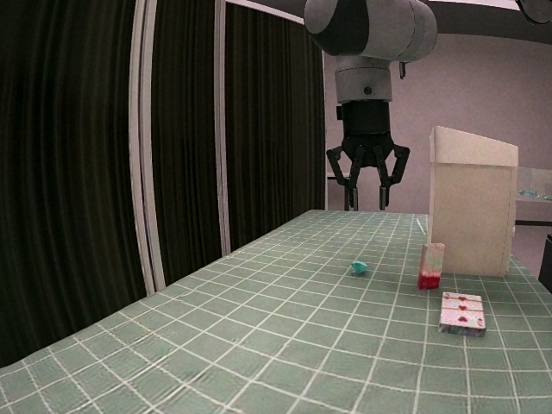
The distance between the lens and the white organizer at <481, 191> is 378 mm.
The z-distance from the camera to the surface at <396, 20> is 248 mm.
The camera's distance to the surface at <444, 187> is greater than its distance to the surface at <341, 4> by 179 mm.
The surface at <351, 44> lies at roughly 262 mm from the camera.
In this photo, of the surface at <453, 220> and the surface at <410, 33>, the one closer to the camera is the surface at <410, 33>.
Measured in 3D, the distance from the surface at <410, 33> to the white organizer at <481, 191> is 277 mm.
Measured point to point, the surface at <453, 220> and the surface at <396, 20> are 323 mm apart.
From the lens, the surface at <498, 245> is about 372 mm away.
